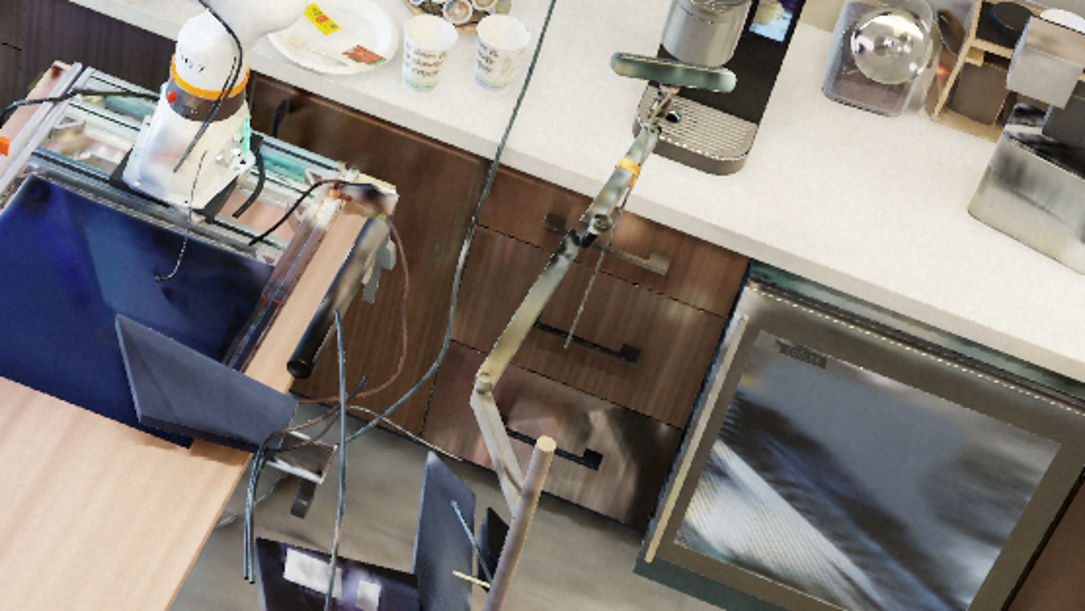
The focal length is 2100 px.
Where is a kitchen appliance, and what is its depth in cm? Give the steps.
Location: (869, 500)
Edge pixels: (693, 416), (1037, 546)
Size in pixels = sqrt((1037 - 693)^2 + (546 - 416)^2) = 368 px
True size: about 60.2 cm
Depth = focal length * true size / size in pixels = 2100 * 60.2 / 368 = 343.5 cm
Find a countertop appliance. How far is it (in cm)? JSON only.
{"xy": [1050, 170], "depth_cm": 335.0}
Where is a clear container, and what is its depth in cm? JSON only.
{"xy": [834, 88], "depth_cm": 362.0}
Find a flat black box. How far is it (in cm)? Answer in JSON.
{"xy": [297, 592], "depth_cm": 265.6}
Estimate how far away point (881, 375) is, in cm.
334.8
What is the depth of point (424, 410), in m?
3.84
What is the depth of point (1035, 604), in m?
3.62
